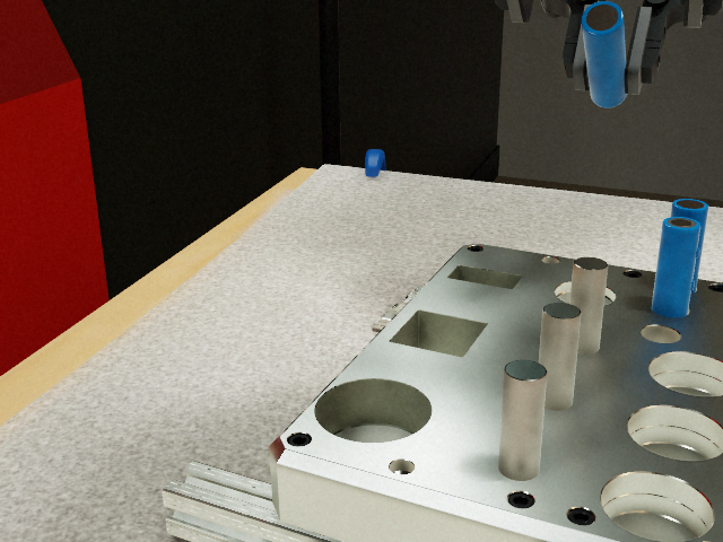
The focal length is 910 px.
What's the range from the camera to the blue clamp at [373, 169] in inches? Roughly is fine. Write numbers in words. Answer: Thirty-four inches
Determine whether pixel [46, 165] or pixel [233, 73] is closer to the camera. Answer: Pixel [46, 165]
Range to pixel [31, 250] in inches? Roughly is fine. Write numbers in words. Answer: Forty-one inches
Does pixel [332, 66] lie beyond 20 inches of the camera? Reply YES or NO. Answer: YES
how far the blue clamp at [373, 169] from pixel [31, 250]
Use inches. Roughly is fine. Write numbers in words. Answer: Seventeen inches
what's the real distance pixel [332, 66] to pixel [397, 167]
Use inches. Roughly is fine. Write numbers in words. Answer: Thirty-seven inches
